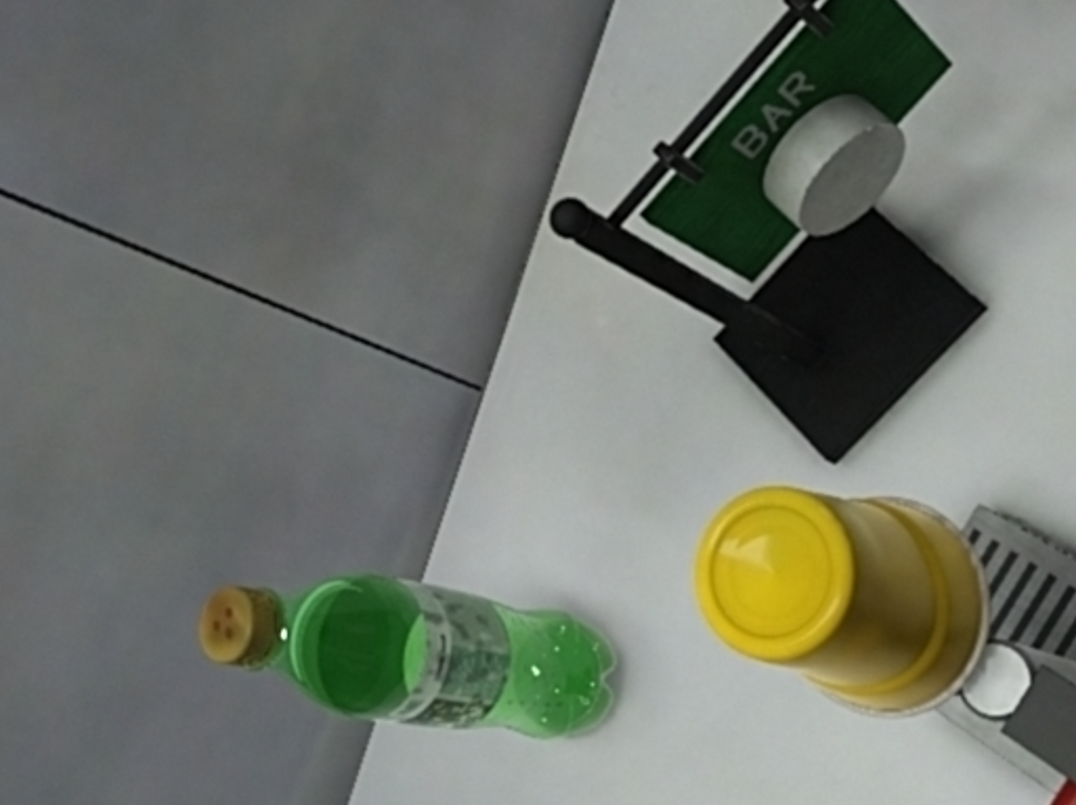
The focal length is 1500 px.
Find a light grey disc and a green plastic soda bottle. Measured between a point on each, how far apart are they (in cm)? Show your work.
Light grey disc: at (802, 175), depth ≈ 58.7 cm
Green plastic soda bottle: at (454, 665), depth ≈ 63.8 cm
Offset across the image ≈ 24.5 cm
Depth offset = 63.8 − 58.7 = 5.1 cm
Total distance = √(offset across the image² + depth offset²) = √(24.5² + 5.1²) = 25.0 cm
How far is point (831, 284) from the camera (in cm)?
71.6
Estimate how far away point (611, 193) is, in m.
0.83
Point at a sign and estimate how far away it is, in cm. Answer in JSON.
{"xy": [848, 305], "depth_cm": 70.8}
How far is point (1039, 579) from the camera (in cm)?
61.6
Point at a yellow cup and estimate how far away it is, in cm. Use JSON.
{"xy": [791, 573], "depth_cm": 43.6}
